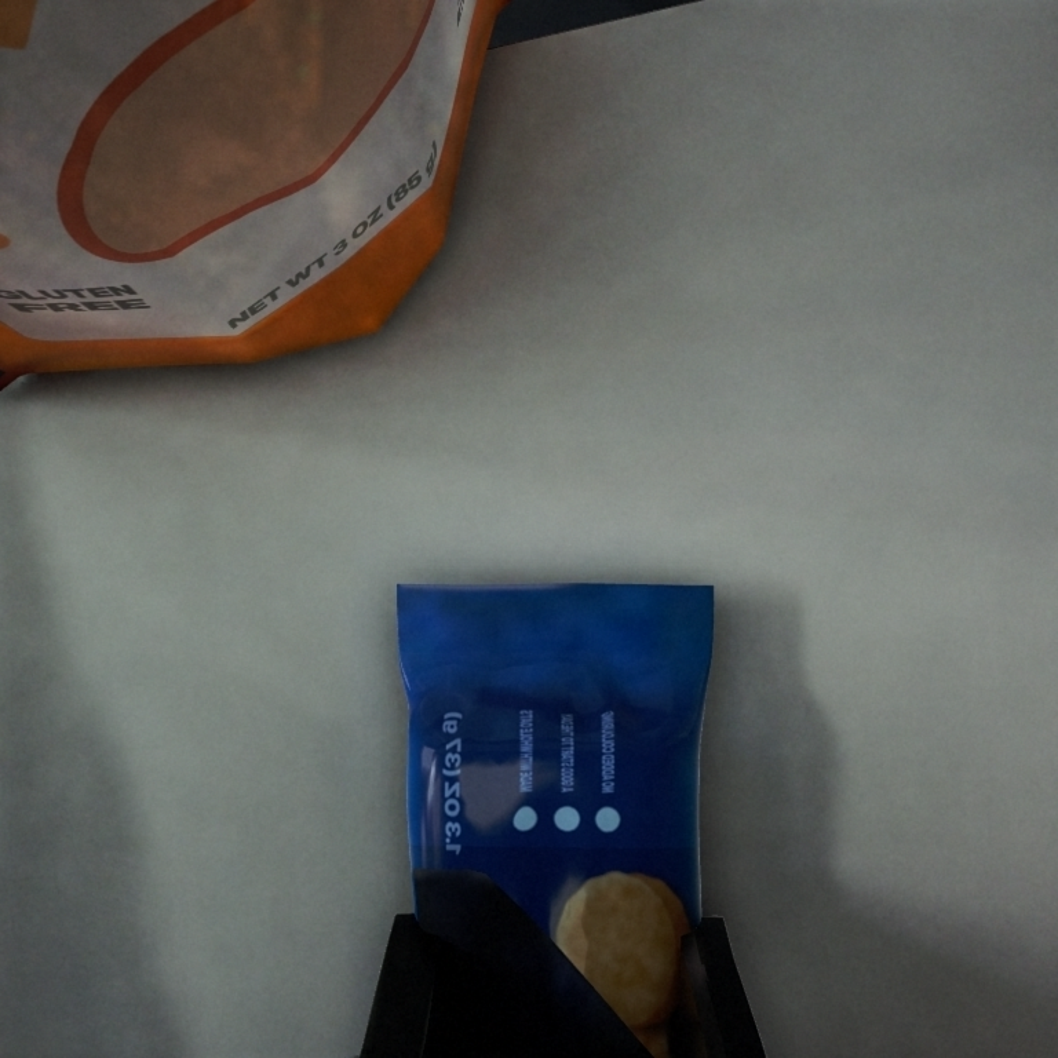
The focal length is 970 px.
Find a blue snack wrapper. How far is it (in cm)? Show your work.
Position in the image: (543, 725)
Edge pixels: (407, 820), (698, 820)
Apparent span = 698 - 407 = 291 px
Physical span ≈ 4.1 cm
Distance = focal length * physical span / apparent span = 970 * 4.1 / 291 = 13.7 cm
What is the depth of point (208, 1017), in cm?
15.0
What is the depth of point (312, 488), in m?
0.166
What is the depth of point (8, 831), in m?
0.155
